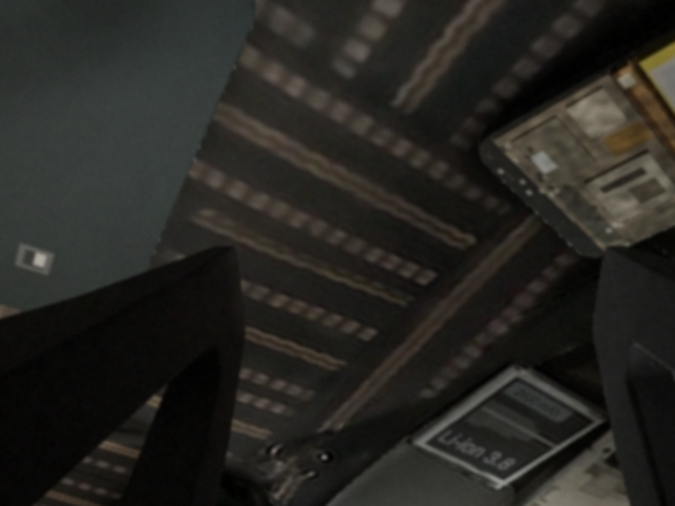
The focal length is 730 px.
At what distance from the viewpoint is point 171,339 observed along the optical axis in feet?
0.243

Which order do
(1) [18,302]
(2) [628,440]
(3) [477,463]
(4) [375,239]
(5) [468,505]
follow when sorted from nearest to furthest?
1. (2) [628,440]
2. (4) [375,239]
3. (1) [18,302]
4. (3) [477,463]
5. (5) [468,505]

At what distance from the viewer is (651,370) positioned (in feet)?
0.284

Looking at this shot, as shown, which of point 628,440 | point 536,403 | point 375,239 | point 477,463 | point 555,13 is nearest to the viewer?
point 628,440

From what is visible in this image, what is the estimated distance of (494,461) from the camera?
31.1 cm

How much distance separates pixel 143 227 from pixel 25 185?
0.034m

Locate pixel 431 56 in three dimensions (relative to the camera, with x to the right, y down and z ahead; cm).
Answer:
(2.4, -5.0, 18.5)

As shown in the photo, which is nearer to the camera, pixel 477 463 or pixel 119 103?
pixel 119 103

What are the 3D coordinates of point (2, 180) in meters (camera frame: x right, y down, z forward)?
(-0.095, -0.021, 0.217)

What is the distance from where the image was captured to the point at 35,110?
19.9cm

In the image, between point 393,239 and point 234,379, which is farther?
point 393,239

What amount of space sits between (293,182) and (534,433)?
0.518 feet

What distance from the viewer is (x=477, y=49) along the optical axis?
183 mm

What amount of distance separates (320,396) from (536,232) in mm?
112

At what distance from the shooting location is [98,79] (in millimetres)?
190

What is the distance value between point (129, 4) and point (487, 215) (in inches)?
4.62

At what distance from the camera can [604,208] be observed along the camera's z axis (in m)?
0.213

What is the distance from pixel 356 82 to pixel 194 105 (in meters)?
0.043

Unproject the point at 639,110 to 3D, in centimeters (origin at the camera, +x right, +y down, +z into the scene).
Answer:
(7.8, -3.7, 18.2)

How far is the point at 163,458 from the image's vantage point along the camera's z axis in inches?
3.35

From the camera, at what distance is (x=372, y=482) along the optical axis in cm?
32.4

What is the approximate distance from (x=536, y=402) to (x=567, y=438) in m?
0.030

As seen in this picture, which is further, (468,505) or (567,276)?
(468,505)
